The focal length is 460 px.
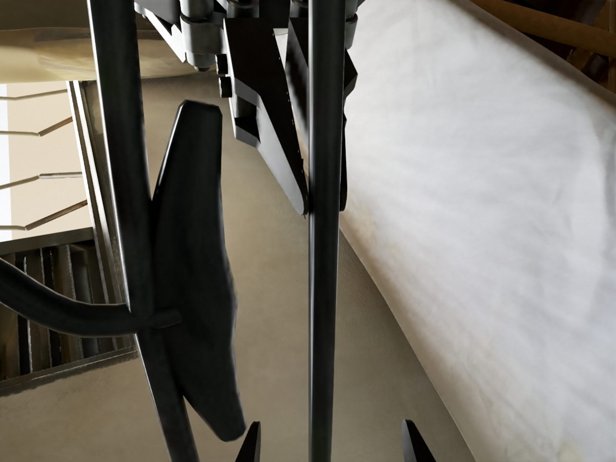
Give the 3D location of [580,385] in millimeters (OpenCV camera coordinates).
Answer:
(210, 119, 351)

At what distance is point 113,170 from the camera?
3.35 inches

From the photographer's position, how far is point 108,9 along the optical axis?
74 mm

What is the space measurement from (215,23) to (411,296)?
45.7 centimetres

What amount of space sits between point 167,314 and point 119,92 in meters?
0.05

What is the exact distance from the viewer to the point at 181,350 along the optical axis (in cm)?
10.6

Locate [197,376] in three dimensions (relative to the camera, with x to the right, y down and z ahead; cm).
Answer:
(-2.7, 3.5, 11.1)

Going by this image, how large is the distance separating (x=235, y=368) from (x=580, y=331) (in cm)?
32.2

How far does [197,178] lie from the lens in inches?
3.57

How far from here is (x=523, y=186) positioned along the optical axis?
366mm

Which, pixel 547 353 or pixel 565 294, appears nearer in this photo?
pixel 565 294

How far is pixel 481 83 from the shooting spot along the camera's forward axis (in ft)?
1.27

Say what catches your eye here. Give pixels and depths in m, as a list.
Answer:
- black plastic hanger (193, 352): 0.107 m

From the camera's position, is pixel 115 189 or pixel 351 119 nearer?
pixel 115 189

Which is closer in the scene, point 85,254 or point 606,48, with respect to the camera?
point 606,48

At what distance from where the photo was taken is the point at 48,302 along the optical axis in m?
0.09

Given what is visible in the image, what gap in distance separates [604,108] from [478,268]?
174 millimetres

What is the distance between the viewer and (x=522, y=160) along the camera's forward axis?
0.36 m
